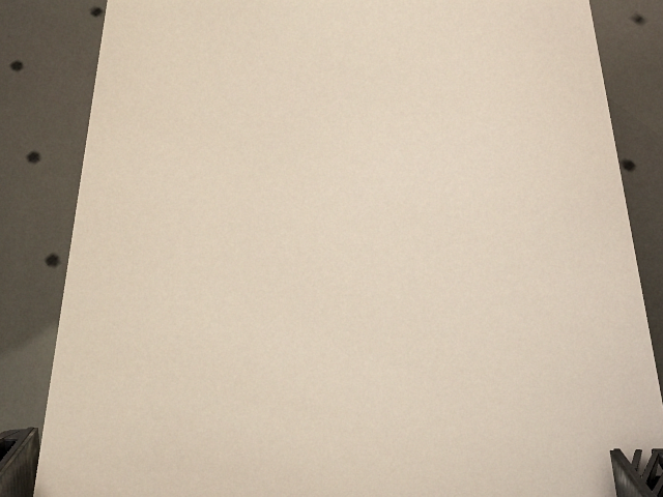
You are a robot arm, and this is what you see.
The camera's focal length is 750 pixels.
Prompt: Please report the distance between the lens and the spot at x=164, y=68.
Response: 5.9 inches

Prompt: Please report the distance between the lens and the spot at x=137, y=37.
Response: 6.0 inches

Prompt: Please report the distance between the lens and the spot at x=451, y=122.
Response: 5.7 inches

